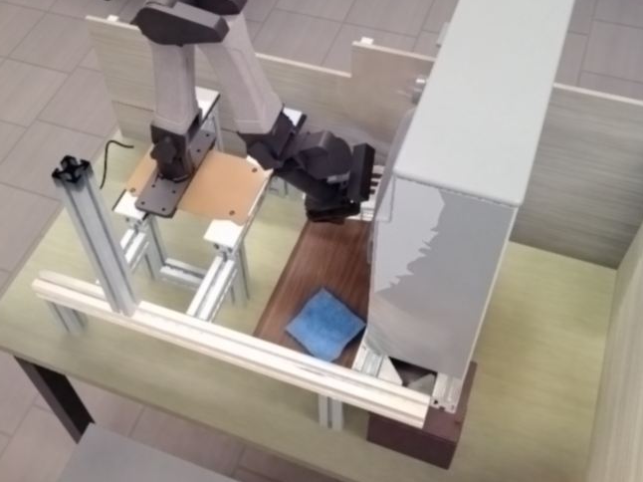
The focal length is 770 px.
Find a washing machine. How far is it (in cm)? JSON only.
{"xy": [416, 323], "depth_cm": 108.2}
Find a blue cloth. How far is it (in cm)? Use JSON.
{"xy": [329, 328], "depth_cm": 126.5}
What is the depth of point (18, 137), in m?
2.81
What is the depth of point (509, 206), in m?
0.82
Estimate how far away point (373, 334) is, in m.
1.16
